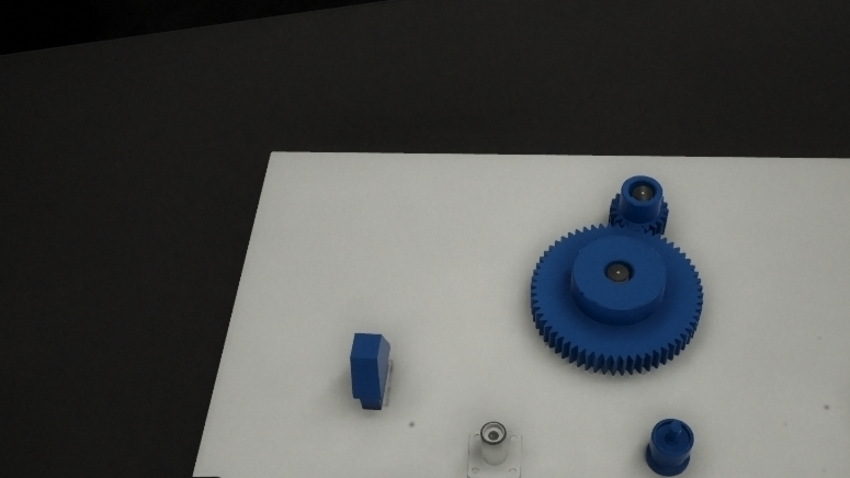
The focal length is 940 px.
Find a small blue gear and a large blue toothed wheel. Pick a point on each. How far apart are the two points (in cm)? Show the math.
Small blue gear: at (627, 209), depth ≈ 35.7 cm
Large blue toothed wheel: at (584, 299), depth ≈ 33.1 cm
Offset across the image ≈ 3.9 cm
Depth offset = 35.7 − 33.1 = 2.6 cm
Distance = √(offset across the image² + depth offset²) = √(3.9² + 2.6²) = 4.7 cm
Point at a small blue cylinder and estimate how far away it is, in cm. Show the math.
Pixel: (665, 458)
Edges: (649, 440), (690, 454)
Size in pixels = √((690 − 649)² + (454 − 440)²) = 43 px
Physical size ≈ 1.4 cm
Distance from the camera = focal length × physical size / size in pixels = 940 × 1.4 / 43 = 30.6 cm
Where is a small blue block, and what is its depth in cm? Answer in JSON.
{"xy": [376, 370], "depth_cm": 31.1}
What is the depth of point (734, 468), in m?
0.31
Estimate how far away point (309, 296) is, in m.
0.36
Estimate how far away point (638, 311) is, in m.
0.33
